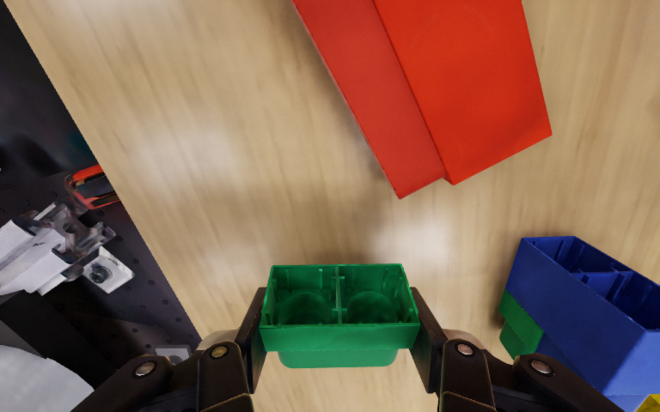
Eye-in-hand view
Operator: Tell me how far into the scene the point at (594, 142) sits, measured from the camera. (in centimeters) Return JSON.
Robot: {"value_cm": 12.3}
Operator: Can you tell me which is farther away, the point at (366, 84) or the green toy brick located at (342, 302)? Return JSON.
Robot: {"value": "green toy brick located at (342, 302)"}
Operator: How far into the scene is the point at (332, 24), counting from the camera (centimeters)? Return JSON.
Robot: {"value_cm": 7.8}
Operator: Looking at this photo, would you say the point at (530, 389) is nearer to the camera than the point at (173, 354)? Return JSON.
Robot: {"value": true}
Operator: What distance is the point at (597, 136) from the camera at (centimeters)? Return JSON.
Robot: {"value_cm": 12.2}
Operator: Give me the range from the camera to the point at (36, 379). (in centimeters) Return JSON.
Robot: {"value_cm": 17.8}
